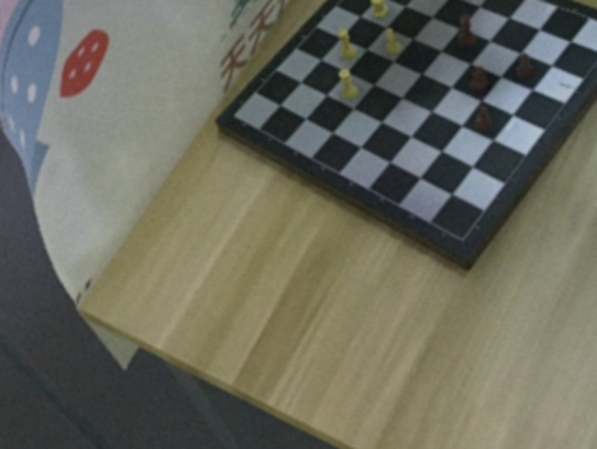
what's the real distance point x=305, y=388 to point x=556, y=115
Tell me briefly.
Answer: The straight-line distance between point x=305, y=388 and point x=556, y=115 is 14.3 in.
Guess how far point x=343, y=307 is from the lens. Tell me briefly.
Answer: In this image, the depth of point x=343, y=307 is roughly 36.5 in.
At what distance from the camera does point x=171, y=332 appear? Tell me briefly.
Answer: In camera coordinates, point x=171, y=332 has a depth of 37.3 in.
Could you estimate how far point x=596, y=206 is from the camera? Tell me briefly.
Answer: From where the picture was taken, point x=596, y=206 is about 36.7 in away.
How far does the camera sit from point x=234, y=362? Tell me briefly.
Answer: Seen from the camera, point x=234, y=362 lies at a depth of 36.1 in.
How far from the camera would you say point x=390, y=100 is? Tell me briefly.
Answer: In this image, the depth of point x=390, y=100 is roughly 40.3 in.
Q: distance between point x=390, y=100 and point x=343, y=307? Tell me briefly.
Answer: The estimated distance from point x=343, y=307 to point x=390, y=100 is 9.3 in.
